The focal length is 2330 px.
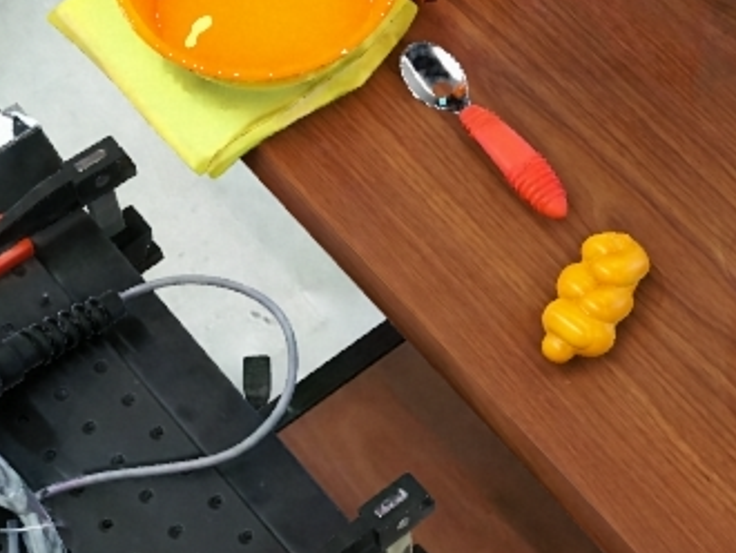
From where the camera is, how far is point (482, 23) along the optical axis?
4.299 feet

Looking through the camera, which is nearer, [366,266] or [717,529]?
[717,529]

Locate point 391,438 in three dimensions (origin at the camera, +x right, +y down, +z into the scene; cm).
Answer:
(2.0, 13.5, 196.2)

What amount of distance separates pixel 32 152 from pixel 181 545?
255 millimetres

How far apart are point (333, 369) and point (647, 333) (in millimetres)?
805

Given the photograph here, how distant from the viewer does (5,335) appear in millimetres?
1246

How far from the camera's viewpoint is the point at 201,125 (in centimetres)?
127.4

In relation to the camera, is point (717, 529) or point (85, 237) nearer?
point (717, 529)

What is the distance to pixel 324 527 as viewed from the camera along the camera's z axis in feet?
3.928

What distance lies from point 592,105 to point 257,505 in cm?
28.7

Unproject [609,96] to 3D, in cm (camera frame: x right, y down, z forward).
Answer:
(13.3, -9.9, 128.1)

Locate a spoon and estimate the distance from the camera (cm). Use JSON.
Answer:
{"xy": [429, 59], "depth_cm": 129.4}

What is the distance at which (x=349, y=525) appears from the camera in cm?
114.8

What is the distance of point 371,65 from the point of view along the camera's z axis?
1.292m

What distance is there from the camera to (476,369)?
1.200 meters

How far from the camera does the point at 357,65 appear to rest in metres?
1.293

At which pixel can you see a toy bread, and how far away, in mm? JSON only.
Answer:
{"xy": [576, 311], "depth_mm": 1187}

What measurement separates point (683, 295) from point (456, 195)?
5.27 inches
